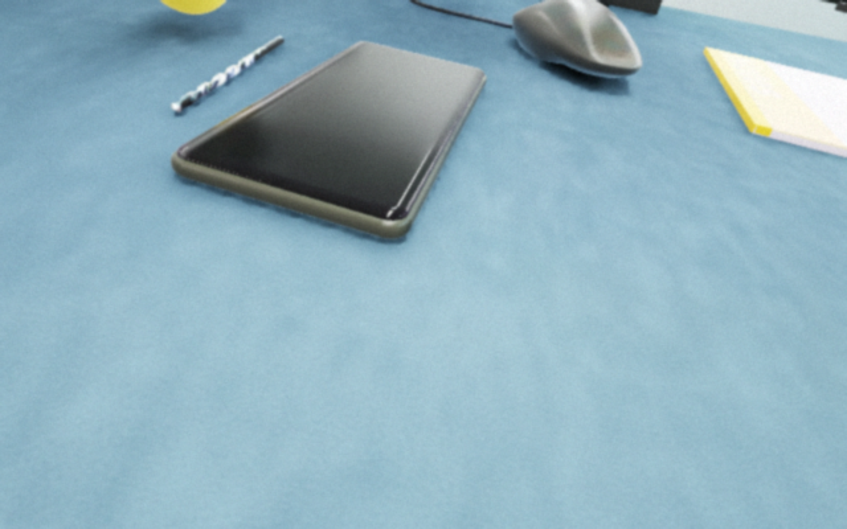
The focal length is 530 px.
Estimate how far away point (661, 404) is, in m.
0.120
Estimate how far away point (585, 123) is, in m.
0.265
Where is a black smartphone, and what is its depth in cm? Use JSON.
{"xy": [343, 152], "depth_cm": 17.5}
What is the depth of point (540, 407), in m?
0.114
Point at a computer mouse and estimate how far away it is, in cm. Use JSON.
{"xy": [549, 24], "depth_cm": 32.7}
